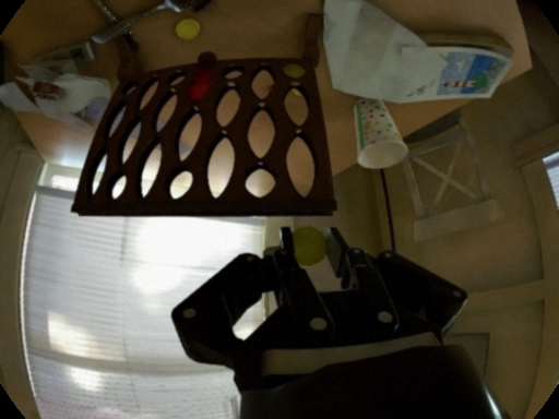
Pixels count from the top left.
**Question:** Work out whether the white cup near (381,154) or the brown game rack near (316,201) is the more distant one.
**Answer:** the white cup

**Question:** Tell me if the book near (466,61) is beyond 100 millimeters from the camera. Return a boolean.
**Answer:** true

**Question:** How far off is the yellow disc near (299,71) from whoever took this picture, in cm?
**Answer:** approx. 23.1 centimeters

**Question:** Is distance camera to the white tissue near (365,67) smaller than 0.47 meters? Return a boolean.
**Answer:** true

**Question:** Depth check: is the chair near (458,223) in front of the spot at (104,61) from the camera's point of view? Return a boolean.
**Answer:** false

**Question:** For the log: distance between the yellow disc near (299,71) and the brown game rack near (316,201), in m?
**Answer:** approx. 0.165 meters

